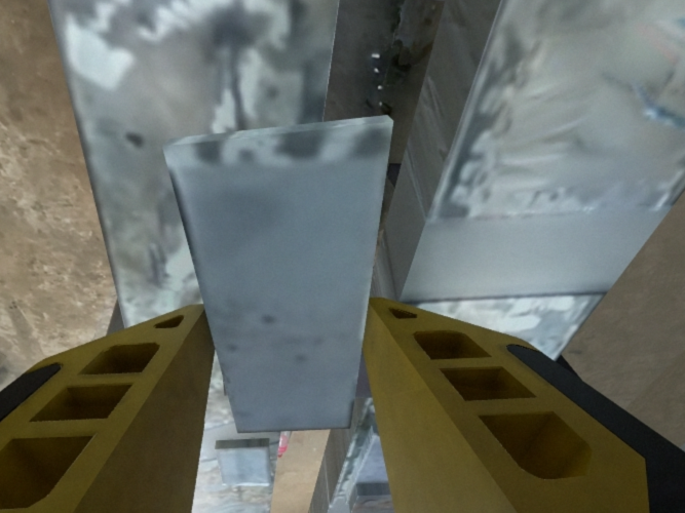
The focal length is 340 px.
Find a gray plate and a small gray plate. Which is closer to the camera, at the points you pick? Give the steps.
Gray plate: at (287, 238), depth ≈ 7.5 cm
Small gray plate: at (238, 468), depth ≈ 21.0 cm
Compare the depths: 7.5 < 21.0
Closer to the camera: gray plate
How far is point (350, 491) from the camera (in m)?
0.237
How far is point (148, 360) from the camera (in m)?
0.072
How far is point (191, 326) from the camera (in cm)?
7.6
